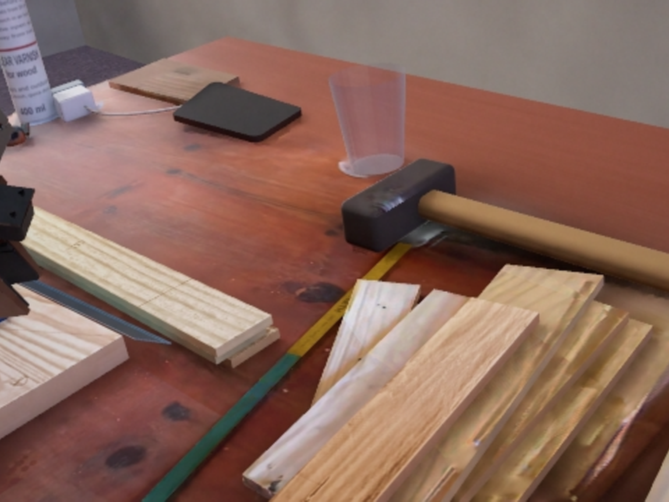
Query: What distance is the sledge hammer at (x=385, y=222) from the camera at (inches)?
Result: 26 inches
Query: distance from camera to the wide pale wooden board at (x=31, y=367) (inches)?
Result: 21 inches
Query: What is the depth value of the surface at (x=349, y=204) (inches)?
Result: 26 inches
Query: depth check: the short wooden slat at (x=441, y=366) vs the long pale wooden slat at (x=218, y=313), which is farther
Result: the long pale wooden slat
Query: Tell me by how much the surface at (x=70, y=325) is farther from the camera than the surface at (x=542, y=442). (Unit: inches)
Result: 6 inches
